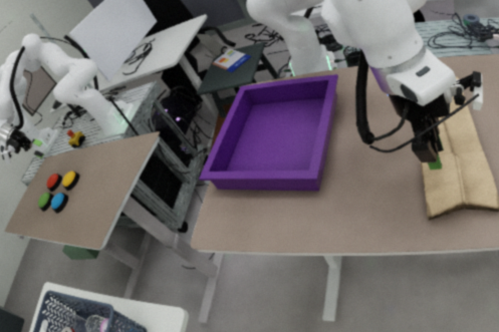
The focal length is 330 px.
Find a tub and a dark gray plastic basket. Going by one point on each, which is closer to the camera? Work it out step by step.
Tub: at (293, 139), depth ≈ 85.2 cm
Dark gray plastic basket: at (86, 308), depth ≈ 70.4 cm
Depths: 70.4 < 85.2
Answer: dark gray plastic basket
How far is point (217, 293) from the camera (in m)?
1.657
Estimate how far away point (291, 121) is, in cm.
89.5
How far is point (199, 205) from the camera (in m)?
2.069
